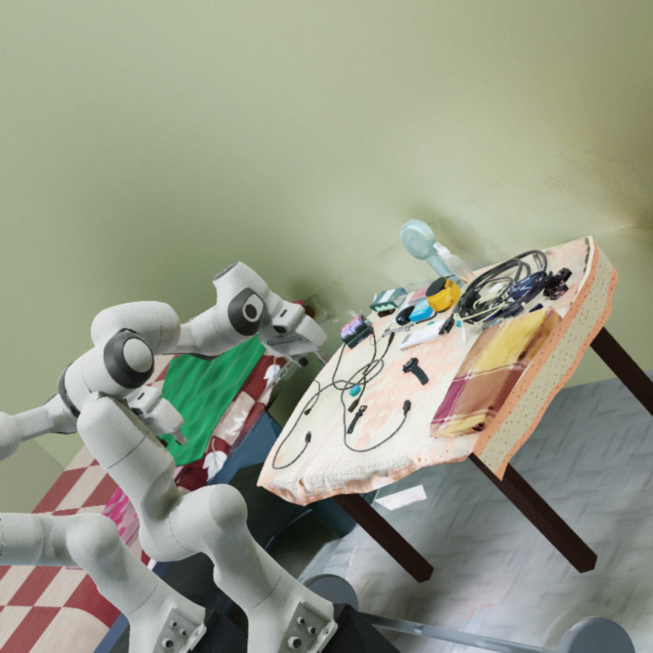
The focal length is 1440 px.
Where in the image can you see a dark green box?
(388,299)

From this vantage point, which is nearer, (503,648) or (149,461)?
(149,461)

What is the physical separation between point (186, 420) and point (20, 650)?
31.76 inches

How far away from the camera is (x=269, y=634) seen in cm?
273.5

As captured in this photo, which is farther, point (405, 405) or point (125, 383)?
point (405, 405)

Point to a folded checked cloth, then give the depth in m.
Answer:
[474, 394], 3.028 m

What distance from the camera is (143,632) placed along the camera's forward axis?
3.143 meters

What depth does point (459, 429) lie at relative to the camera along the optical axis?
9.781ft

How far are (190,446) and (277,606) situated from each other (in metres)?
1.263

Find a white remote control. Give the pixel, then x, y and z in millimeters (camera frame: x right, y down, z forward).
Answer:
(434, 330), at (260, 9, 3450)

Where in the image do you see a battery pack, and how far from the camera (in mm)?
(361, 331), 3778 mm

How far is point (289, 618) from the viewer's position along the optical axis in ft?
8.994

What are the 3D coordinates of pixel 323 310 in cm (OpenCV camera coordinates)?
(-0.9, -4.6, 420.4)

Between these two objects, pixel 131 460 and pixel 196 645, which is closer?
pixel 131 460

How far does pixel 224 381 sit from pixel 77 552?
1188 millimetres

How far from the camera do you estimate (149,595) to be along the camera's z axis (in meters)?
3.142

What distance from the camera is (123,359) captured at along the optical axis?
8.614 ft

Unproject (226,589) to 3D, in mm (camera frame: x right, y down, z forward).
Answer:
(-190, 501, 2736)

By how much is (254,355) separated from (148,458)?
1502 mm

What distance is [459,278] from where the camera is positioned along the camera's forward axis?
3536 millimetres

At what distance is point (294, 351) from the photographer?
3.127 meters
